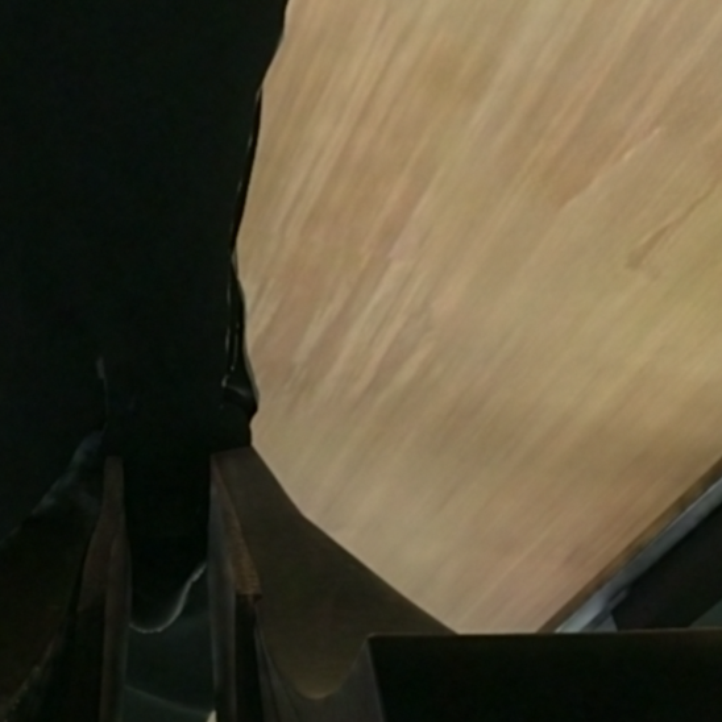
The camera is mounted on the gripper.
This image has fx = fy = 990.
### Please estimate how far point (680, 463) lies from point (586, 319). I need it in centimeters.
Just about 8.0 cm.

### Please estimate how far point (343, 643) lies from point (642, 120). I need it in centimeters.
Just about 16.8 cm.

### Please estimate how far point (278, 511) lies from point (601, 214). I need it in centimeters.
Just about 14.8 cm.

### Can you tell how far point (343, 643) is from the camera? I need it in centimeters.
Roughly 7.9 cm from the viewpoint.

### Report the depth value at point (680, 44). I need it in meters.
About 0.203 m.

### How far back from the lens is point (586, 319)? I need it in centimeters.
26.2 cm, roughly.

